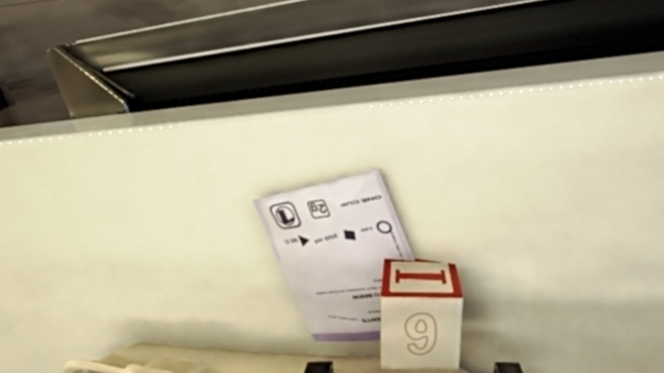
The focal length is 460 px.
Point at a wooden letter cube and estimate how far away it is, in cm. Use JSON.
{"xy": [416, 284], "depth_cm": 16.8}
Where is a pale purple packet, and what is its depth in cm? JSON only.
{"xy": [341, 218], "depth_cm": 18.3}
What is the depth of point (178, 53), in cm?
24.1
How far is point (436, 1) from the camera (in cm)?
19.8
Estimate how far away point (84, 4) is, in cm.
120.7
